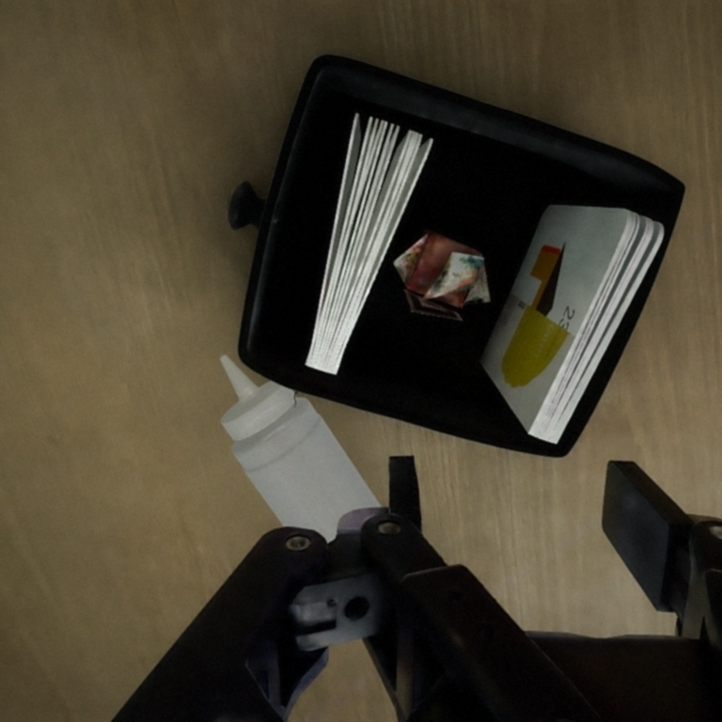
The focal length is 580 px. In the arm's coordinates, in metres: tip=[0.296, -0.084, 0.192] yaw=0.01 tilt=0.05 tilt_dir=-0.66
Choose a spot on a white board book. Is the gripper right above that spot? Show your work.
White board book: pixel (400, 187)
Going straight down, the gripper lands at: (439, 347)
Gap right in the picture ≈ -0.028 m
Gap up in the picture ≈ 0.083 m
Picture right, in the arm's axes = (cos(yaw), sin(yaw)) = (cos(0.01), sin(0.01)) = (1.000, 0.010)
Picture up, in the arm's axes = (-sin(yaw), cos(yaw)) = (-0.010, 1.000)
Move = gap right × picture right + gap up × picture up = -0.028 × (1.000, 0.010) + 0.083 × (-0.010, 1.000) = (-0.029, 0.083) m
New position = tip + move = (0.296, -0.084) + (-0.029, 0.083) = (0.267, -0.001) m
Distance to move = √((-0.029)² + 0.083²) = 0.088 m
Lined up (within 0.02 m)? 0.088 ≥ 0.02, so no
